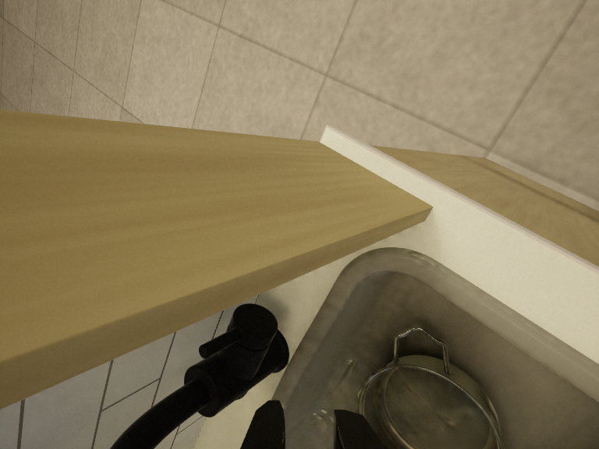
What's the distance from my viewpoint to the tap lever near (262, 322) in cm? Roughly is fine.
Around 22 cm.
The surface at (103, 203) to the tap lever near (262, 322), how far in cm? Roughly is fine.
16 cm or so.
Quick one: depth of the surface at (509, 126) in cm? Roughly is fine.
Roughly 74 cm.
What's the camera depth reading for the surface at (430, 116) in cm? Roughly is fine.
It's about 82 cm away.
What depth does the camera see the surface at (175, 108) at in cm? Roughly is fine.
Maybe 133 cm.
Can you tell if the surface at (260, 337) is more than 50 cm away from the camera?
No
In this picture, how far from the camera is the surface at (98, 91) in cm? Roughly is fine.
It's roughly 163 cm from the lens.
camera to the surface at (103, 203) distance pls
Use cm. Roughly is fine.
Estimated at 7 cm.
